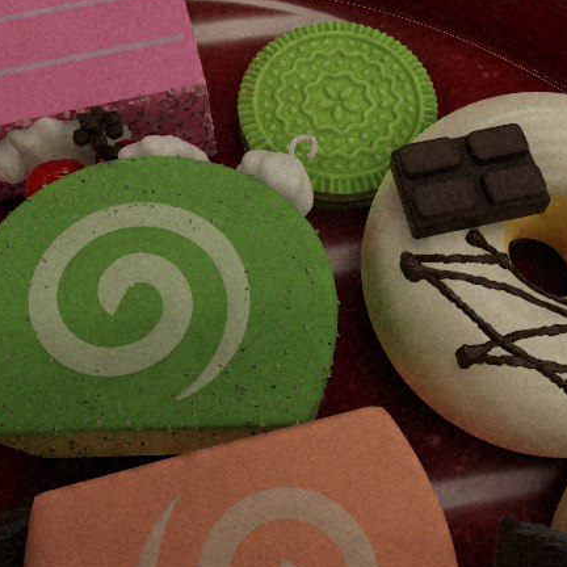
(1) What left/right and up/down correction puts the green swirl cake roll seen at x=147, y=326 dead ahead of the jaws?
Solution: 0.8 inches left; 1.1 inches up.
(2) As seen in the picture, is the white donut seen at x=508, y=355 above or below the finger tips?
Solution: Above.
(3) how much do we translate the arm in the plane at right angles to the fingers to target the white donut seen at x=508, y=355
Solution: 1.4 inches right; 0.8 inches up.
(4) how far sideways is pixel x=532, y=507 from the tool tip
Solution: 1.8 inches right.
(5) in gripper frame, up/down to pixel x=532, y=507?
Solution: 0.7 inches down.
